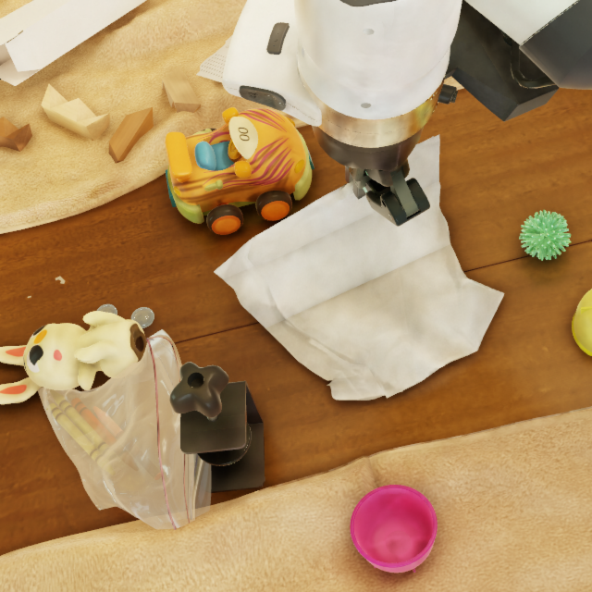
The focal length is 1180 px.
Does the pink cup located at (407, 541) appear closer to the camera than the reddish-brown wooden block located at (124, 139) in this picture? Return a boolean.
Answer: True
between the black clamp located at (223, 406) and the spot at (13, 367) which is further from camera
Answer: The spot at (13, 367)
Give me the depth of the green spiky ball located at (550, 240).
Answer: 92.1 centimeters
